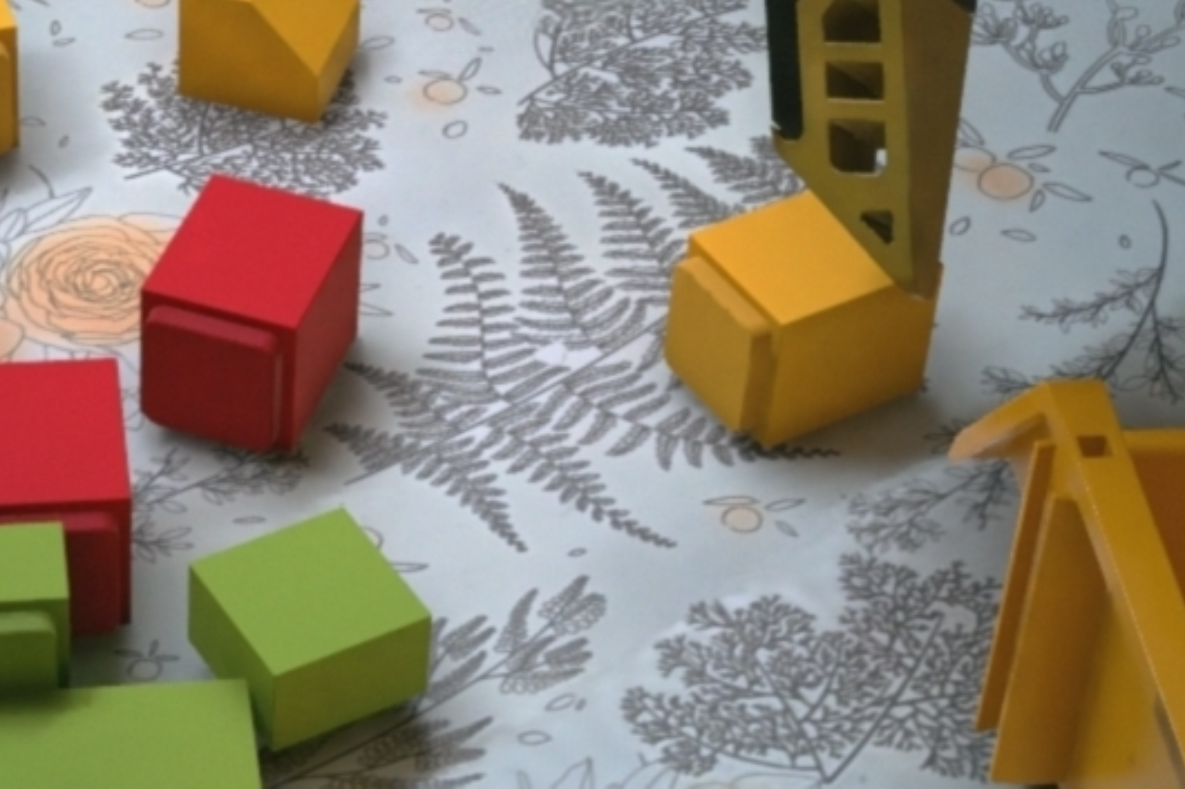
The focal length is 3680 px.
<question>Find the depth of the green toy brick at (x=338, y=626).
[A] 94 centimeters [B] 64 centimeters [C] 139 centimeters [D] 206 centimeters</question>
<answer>B</answer>
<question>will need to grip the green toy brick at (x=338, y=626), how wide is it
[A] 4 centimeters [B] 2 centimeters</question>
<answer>A</answer>
